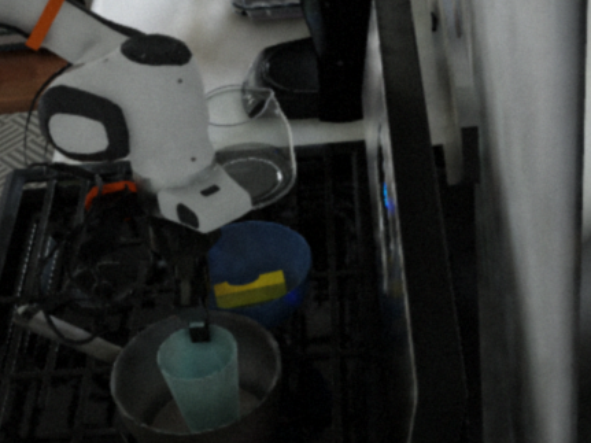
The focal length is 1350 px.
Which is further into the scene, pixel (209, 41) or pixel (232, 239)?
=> Pixel (209, 41)
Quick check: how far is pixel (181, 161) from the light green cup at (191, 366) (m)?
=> Roughly 0.28 meters
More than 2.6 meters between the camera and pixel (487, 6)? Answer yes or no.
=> No
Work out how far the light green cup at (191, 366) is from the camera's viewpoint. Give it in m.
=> Roughly 1.54 meters
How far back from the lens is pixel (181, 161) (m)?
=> Roughly 1.37 meters
